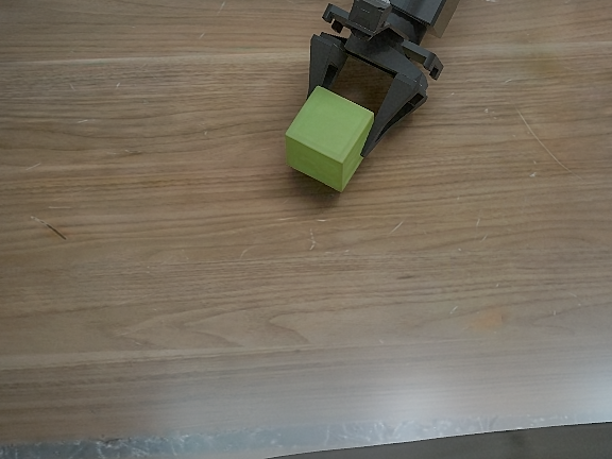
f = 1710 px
The distance between the lens and the green block located at (341,139) is 1.4 m.
Looking through the camera, point (544,377) is about 1.4 m away.
